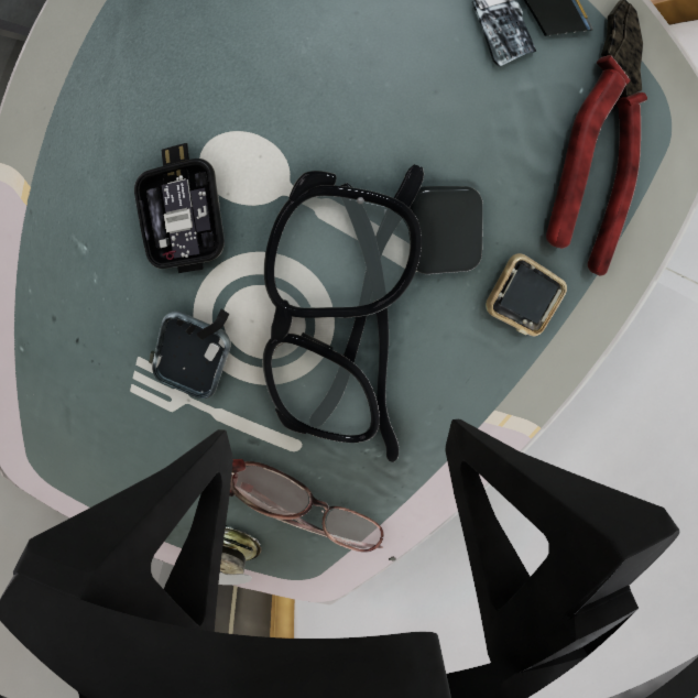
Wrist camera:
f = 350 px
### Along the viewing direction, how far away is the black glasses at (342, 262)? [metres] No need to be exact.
0.15

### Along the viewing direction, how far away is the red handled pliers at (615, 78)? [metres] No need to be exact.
0.10

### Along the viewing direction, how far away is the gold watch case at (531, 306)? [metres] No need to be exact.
0.17

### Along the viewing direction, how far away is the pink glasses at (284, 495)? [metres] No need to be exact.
0.21

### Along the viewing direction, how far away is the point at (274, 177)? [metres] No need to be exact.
0.14

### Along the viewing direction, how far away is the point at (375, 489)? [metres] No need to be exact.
0.24

